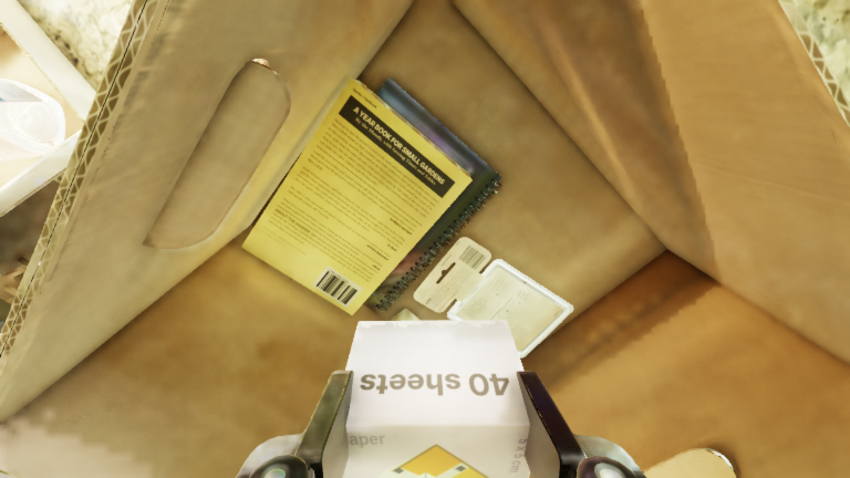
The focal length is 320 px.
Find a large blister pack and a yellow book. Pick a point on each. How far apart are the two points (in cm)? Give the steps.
Large blister pack: pixel (484, 294), depth ≈ 38.3 cm
Yellow book: pixel (312, 226), depth ≈ 32.6 cm
Difference across the image ≈ 19.9 cm
Depth difference = 38.3 - 32.6 = 5.7 cm
Total distance = √(difference across the image² + depth difference²) = √(19.9² + 5.7²) = 20.7 cm
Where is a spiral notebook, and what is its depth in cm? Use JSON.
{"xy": [474, 190], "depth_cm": 34.4}
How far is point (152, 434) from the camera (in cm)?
18.9
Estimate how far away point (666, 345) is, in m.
0.316
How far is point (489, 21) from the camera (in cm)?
24.3
